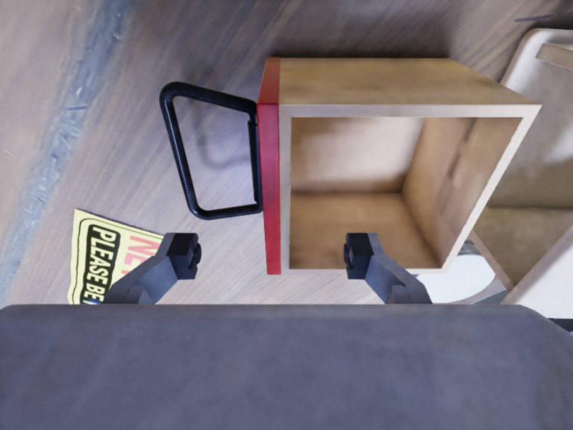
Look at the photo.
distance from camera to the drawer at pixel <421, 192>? About 217 millimetres.
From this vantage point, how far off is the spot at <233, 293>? About 357 millimetres.
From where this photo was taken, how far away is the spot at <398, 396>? About 78 millimetres.
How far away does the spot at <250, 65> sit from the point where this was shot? About 192 millimetres.
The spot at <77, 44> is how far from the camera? About 184 millimetres.
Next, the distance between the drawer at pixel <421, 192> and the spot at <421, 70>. About 88 millimetres.
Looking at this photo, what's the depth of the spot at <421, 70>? About 165 millimetres.
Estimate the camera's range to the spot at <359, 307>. About 100 millimetres.
